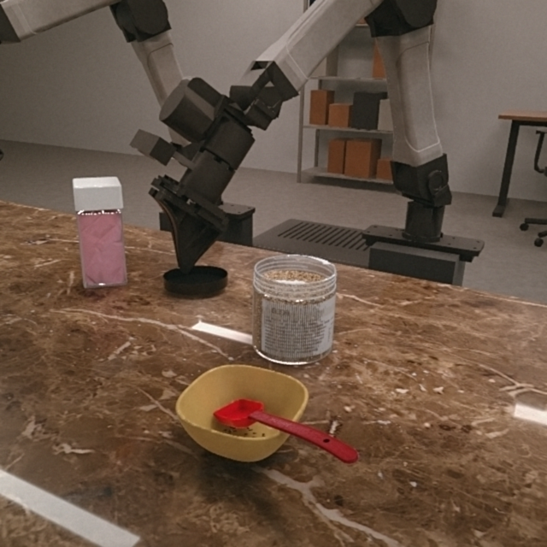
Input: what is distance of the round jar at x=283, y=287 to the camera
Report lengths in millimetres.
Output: That's 518 mm.
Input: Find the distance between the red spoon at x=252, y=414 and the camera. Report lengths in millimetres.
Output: Roughly 415 mm from the viewpoint.
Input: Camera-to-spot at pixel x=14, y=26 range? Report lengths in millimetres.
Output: It's roughly 813 mm from the lens.
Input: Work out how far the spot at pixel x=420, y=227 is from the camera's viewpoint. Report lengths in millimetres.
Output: The spot at pixel x=420, y=227 sits about 910 mm away.
